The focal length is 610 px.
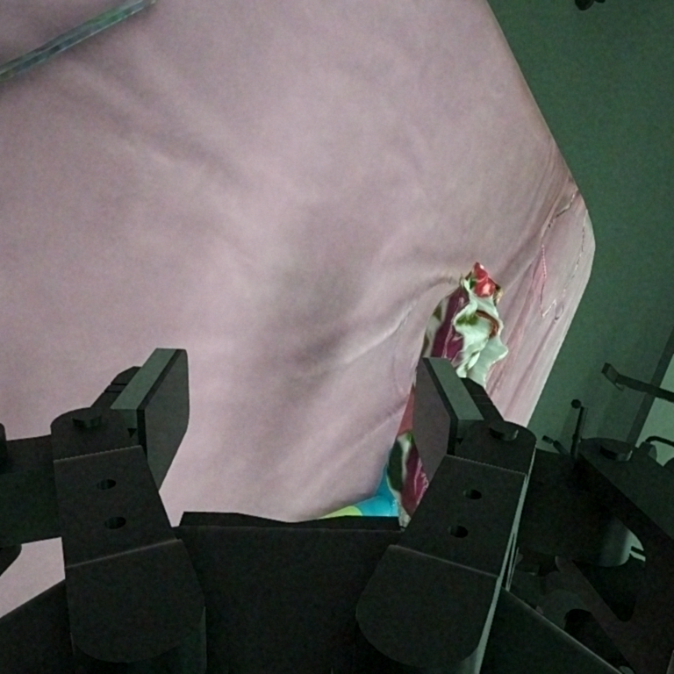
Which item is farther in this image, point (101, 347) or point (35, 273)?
point (101, 347)

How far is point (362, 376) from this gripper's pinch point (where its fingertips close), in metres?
0.25

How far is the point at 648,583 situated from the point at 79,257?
208 mm

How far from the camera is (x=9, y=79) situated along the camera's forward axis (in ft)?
0.63

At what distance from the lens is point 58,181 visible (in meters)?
0.21

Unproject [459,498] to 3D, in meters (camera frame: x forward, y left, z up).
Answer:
(0.082, -0.016, -0.022)

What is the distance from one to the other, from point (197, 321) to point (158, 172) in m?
0.07

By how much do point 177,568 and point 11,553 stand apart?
0.202 feet

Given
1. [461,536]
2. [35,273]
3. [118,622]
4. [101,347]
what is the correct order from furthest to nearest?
[101,347] → [35,273] → [461,536] → [118,622]

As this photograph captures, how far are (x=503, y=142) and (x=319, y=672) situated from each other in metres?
0.44

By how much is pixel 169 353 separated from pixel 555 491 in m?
0.09

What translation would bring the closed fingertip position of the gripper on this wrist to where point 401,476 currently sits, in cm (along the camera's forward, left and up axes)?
(6.8, -3.2, -3.7)

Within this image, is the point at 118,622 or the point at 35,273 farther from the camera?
the point at 35,273

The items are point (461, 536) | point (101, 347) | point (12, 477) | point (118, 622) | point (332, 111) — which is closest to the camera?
point (118, 622)

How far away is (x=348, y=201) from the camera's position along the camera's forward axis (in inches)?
13.16

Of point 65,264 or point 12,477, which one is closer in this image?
point 12,477

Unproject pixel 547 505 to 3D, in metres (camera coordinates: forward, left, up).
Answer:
(0.107, -0.037, -0.029)

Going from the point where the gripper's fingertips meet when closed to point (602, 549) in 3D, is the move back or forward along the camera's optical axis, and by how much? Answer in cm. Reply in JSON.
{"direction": "back", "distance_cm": 4.8}

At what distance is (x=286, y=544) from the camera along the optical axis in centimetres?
8.1

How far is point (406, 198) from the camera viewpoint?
375mm

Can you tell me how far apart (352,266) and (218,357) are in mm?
101

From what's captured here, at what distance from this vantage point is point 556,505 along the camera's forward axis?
0.11 meters

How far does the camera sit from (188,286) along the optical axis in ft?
0.89

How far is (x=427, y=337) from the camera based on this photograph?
216mm

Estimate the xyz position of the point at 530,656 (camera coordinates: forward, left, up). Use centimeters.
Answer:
(6.5, -2.1, -3.4)

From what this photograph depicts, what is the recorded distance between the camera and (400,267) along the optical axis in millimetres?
394

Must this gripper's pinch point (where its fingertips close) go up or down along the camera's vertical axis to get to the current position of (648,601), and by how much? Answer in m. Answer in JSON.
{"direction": "down", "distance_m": 0.025}
